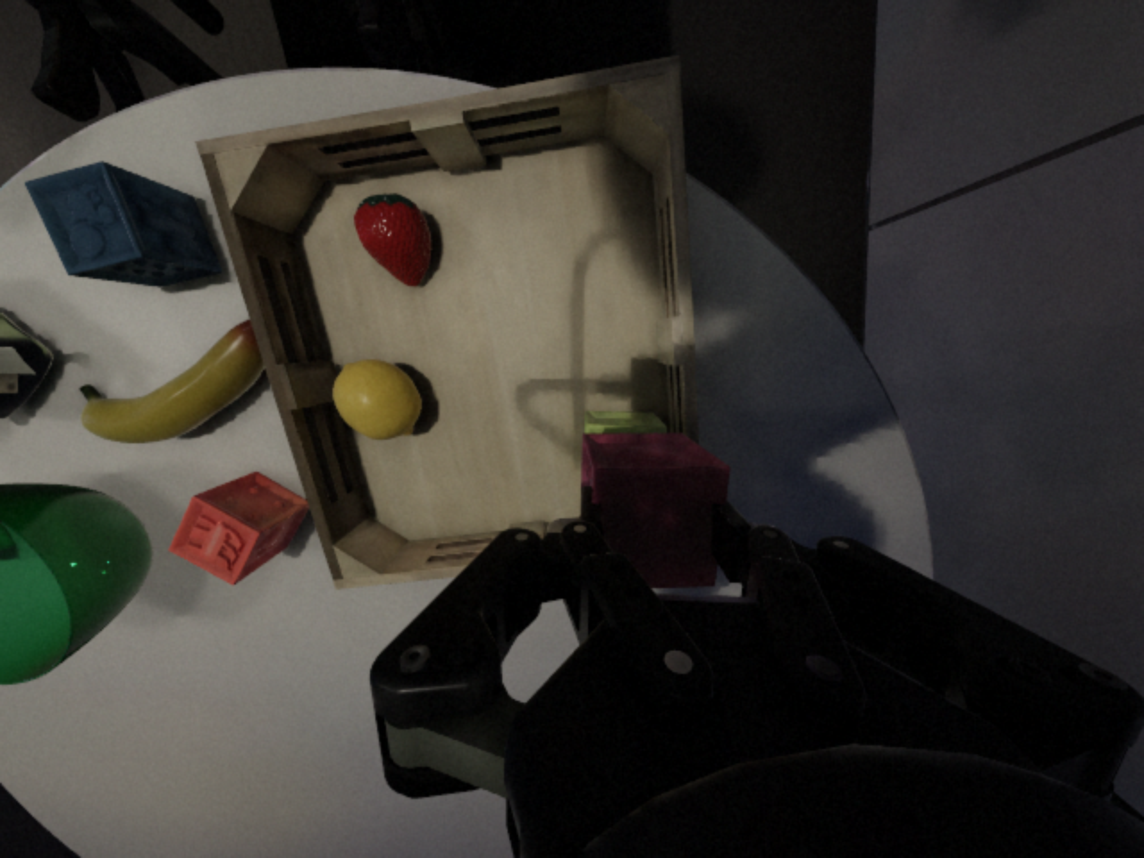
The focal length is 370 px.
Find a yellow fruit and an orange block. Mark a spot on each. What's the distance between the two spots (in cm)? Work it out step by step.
Yellow fruit: at (395, 403), depth ~ 25.2 cm
Orange block: at (267, 512), depth ~ 29.2 cm
Difference across the image ~ 14.8 cm
Depth difference = 29.2 - 25.2 = 4.0 cm
Distance = sqrt(difference across the image**2 + depth difference**2) = sqrt(14.8**2 + 4.0**2) = 15.3 cm
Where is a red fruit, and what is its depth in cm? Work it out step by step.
Pixel: (388, 236)
Edges: (374, 259), (421, 211)
Apparent span = sqrt((421 - 374)**2 + (259 - 211)**2) = 67 px
True span ~ 4.4 cm
Depth = focal length * true span / apparent span = 370 * 4.4 / 67 = 24.3 cm
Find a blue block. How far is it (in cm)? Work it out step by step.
Pixel: (106, 240)
Edges: (106, 162), (138, 283)
Apparent span = sqrt((138 - 106)**2 + (283 - 162)**2) = 125 px
True span ~ 8.0 cm
Depth = focal length * true span / apparent span = 370 * 8.0 / 125 = 23.7 cm
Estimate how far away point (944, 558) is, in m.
0.824
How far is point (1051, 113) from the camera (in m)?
0.551
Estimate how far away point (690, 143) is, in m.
0.893
